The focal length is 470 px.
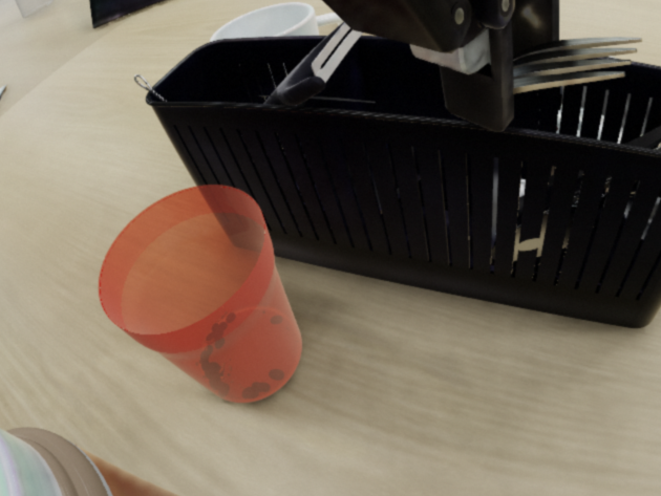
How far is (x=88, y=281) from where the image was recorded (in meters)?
0.300

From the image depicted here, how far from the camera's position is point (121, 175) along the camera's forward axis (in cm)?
37.8

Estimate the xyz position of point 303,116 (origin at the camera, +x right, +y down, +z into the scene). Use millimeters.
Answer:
(-11, -49, 172)

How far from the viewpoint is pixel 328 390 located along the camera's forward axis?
21.3cm

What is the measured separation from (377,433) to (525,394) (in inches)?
2.68

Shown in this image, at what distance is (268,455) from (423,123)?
15.7 centimetres

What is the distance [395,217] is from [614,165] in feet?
0.313

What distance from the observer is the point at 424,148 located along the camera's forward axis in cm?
15.9

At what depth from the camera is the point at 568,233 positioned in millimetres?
165

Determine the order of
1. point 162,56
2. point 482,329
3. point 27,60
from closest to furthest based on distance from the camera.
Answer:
point 482,329 < point 162,56 < point 27,60

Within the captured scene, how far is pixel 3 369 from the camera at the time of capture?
10.45 inches

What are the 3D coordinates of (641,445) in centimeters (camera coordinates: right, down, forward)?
(13.0, 8.8, 15.6)

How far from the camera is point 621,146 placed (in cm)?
12.1

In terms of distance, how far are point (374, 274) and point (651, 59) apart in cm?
34.9

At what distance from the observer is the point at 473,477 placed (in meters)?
0.171

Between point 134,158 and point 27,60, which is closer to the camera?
point 134,158

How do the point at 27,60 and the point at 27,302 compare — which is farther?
the point at 27,60

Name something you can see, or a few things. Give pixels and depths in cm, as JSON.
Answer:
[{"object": "orange cup", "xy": [214, 296], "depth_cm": 24.2}, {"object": "fork", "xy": [539, 67], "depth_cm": 11.2}]
